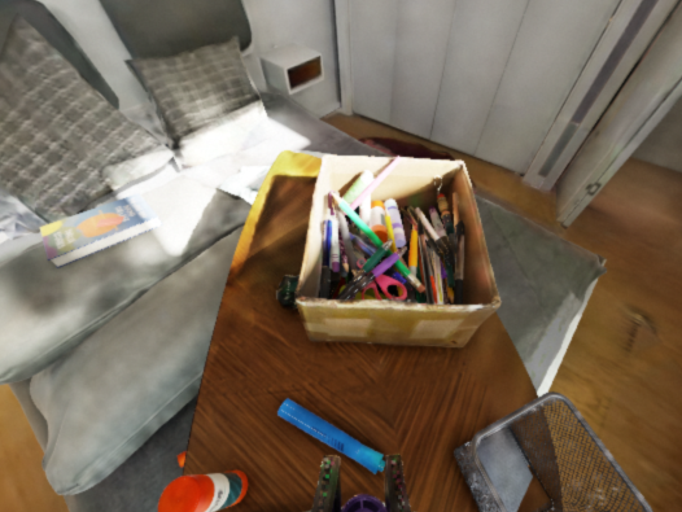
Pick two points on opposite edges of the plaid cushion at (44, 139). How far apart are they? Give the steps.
True size: about 46.8 cm
Edges: (1, 188), (93, 86)
Size in the image = sqrt((93 - 1)^2 + (188 - 86)^2) = 137 px
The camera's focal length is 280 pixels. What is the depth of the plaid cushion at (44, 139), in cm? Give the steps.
Depth = focal length * true size / size in the image = 280 * 46.8 / 137 = 95.6 cm
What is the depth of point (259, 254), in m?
0.436
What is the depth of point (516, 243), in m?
1.045
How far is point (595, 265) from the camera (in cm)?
102.8
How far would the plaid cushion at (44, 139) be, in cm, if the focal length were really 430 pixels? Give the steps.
Depth = focal length * true size / size in the image = 430 * 46.8 / 137 = 146.9 cm
